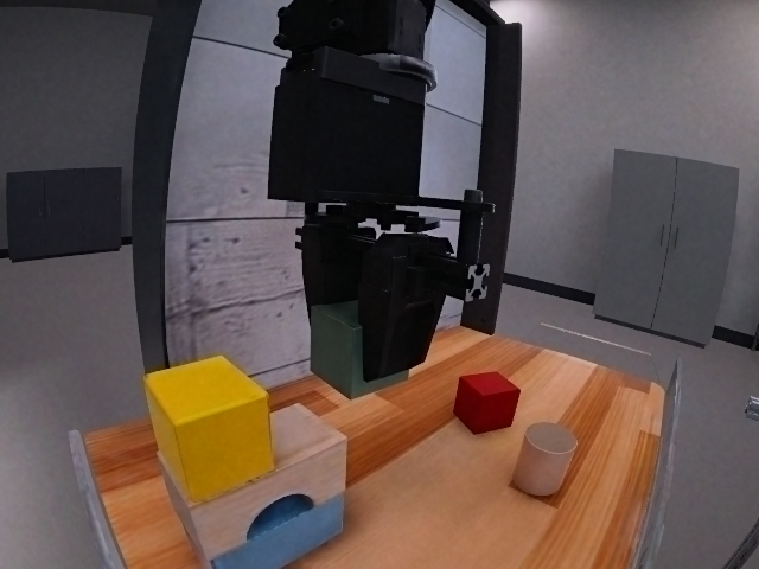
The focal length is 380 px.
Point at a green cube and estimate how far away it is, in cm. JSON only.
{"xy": [342, 355], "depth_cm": 13.4}
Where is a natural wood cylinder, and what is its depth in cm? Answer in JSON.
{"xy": [542, 455], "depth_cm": 16.3}
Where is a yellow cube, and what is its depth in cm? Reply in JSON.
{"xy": [227, 407], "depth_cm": 8.9}
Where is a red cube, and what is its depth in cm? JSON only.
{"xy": [486, 401], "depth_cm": 21.9}
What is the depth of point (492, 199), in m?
0.388
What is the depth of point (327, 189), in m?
0.108
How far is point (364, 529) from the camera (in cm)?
14.6
